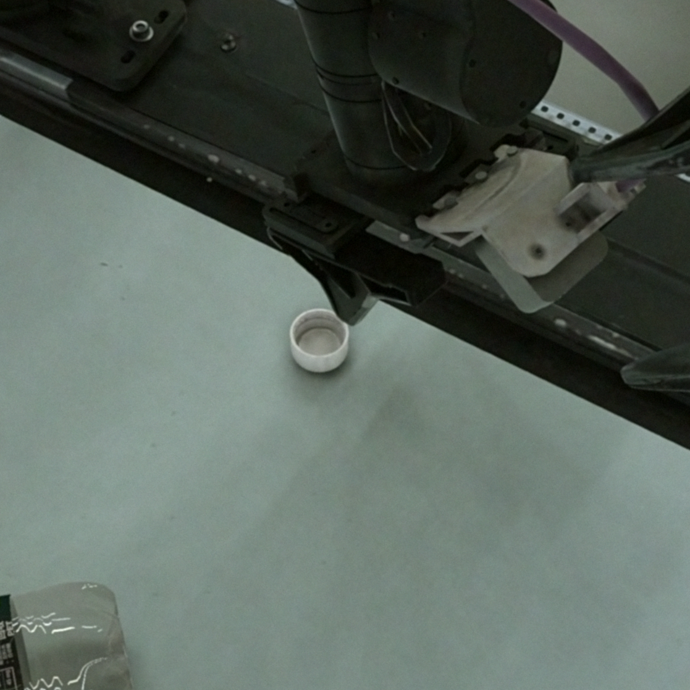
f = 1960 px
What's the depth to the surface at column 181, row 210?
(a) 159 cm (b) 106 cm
b
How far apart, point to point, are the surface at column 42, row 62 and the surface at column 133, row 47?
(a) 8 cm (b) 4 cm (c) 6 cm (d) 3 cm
c
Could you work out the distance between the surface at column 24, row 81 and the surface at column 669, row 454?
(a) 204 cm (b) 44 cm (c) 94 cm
b
